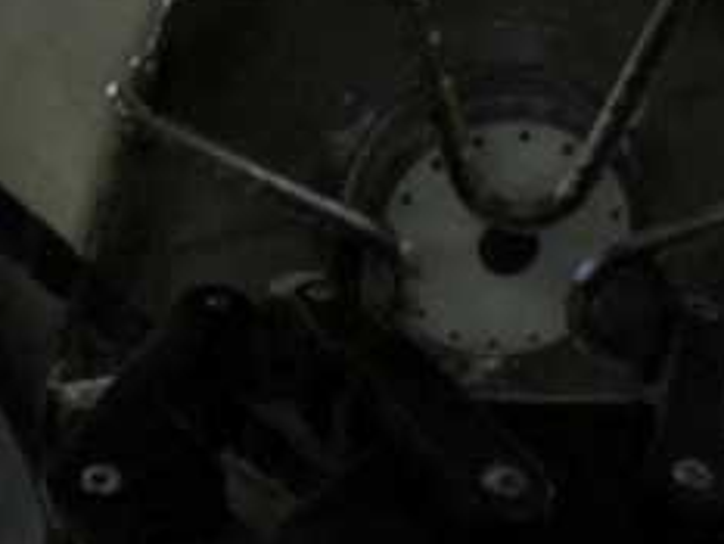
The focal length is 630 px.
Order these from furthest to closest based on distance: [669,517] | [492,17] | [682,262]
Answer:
[682,262]
[492,17]
[669,517]

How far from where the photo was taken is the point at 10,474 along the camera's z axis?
23.1 centimetres

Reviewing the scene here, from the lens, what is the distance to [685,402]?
0.085 m

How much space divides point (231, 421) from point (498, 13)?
0.132m

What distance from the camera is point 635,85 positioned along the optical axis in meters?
0.122

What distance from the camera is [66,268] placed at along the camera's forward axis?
124 mm

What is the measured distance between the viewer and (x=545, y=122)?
158 mm

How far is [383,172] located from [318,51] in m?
0.044

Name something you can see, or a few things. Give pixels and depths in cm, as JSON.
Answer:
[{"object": "grate", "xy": [352, 222], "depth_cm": 14.1}]

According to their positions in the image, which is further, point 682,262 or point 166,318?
point 682,262

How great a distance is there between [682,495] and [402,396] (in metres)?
0.040

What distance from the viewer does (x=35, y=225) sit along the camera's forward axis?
0.122 m

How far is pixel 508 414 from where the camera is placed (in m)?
0.094

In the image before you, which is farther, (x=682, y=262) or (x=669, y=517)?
(x=682, y=262)

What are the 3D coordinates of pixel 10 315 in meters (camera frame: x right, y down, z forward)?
(-0.126, 0.019, 0.202)

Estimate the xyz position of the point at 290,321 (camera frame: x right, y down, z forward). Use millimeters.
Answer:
(-14, 10, 119)

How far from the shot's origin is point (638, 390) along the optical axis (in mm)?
229

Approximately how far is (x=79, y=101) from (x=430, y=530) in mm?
153
